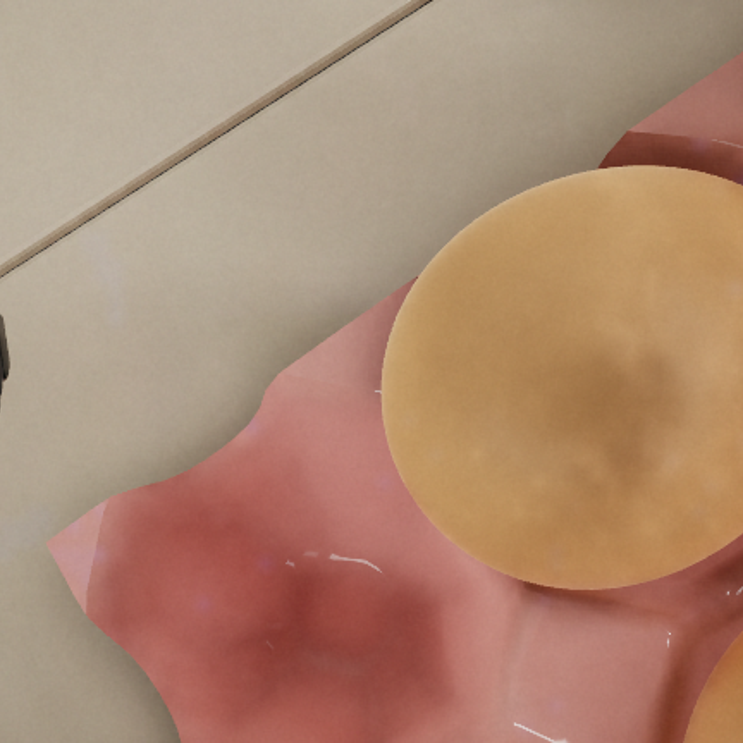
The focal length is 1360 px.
1. what is distance of the egg at (587, 300) to the camera
Tell me briefly.
Looks like 12.3 cm.
2. Looking at the image, is the egg at (587, 300) situated on the gripper's left or right? Tell me briefly.
Right for the egg at (587, 300).
3. how much left or right till im lined up with the spot at (305, 657)
Tell me briefly.
My estimate is 0.6 cm left.
4. fingertips to the spot at (305, 657), forward component along the gripper's pointing direction only? Tell me briefly.
About 4.1 cm.
5. How far would my fingertips travel in a straight line to get to the spot at (362, 448)? Tell me briefly.
It's 5.9 cm.
